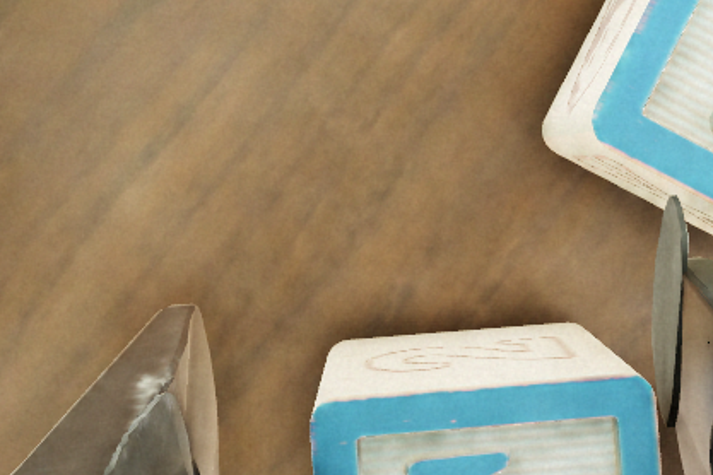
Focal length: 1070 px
### What lateral correction lines the TCP up with pixel 380,28? (in cm) Count right as positive.
-0.4

### Is it an upward or downward move in the gripper's image to point at pixel 7,395?
down

### How far to go forward till I'm level with pixel 233,62? (in cm)
3.5

